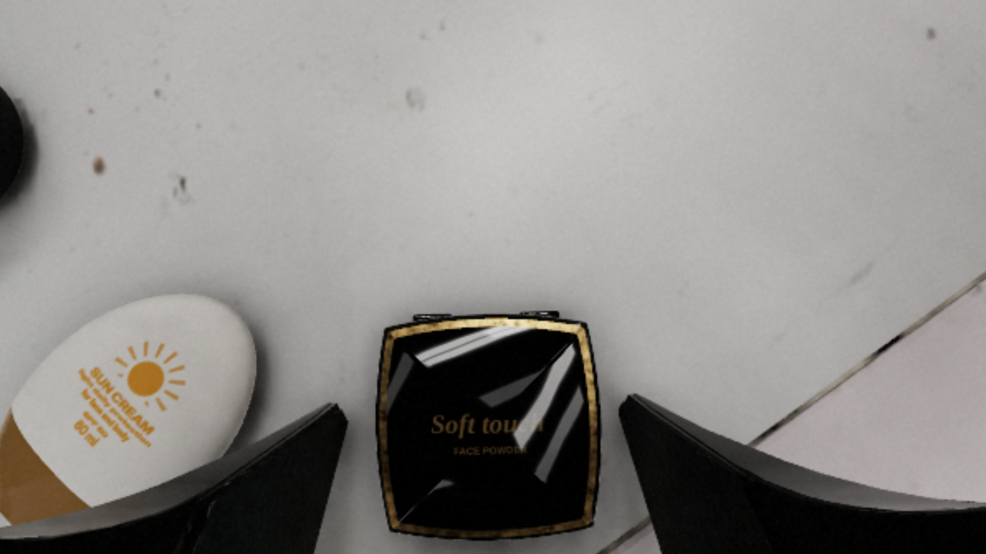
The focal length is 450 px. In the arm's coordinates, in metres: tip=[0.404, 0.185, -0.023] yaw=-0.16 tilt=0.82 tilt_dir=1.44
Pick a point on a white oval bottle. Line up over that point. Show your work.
White oval bottle: pixel (192, 358)
Where the gripper would land: (480, 398)
Error right in the image ≈ -0.086 m
Error up in the image ≈ 0.014 m
Image right, in the arm's axes = (cos(yaw), sin(yaw)) = (cos(-0.16), sin(-0.16)) = (0.987, -0.159)
Image up, in the arm's axes = (-sin(yaw), cos(yaw)) = (0.159, 0.987)
Move = error right × image right + error up × image up = -0.086 × (0.987, -0.159) + 0.014 × (0.159, 0.987) = (-0.083, 0.027) m
New position = tip + move = (0.404, 0.185) + (-0.083, 0.027) = (0.321, 0.212) m
Distance to move = √((-0.083)² + 0.027²) = 0.087 m
Lined up before the move (within 0.02 m)? 0.087 ≥ 0.02, so no
